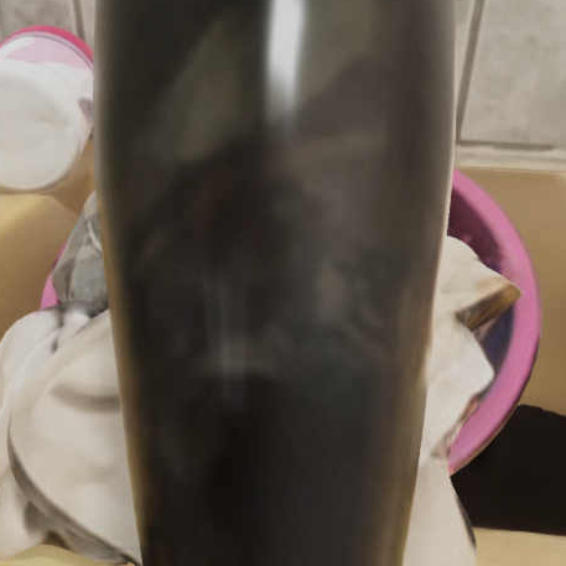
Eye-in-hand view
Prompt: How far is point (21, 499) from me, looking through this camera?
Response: ~21.1cm.

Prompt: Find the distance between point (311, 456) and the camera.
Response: ~9.5cm.

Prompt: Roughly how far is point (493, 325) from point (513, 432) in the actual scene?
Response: ~20.4cm.

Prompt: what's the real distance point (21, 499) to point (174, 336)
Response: ~15.7cm.

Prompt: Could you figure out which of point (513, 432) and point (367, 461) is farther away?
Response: Point (513, 432).

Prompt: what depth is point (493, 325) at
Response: ~30.6cm.

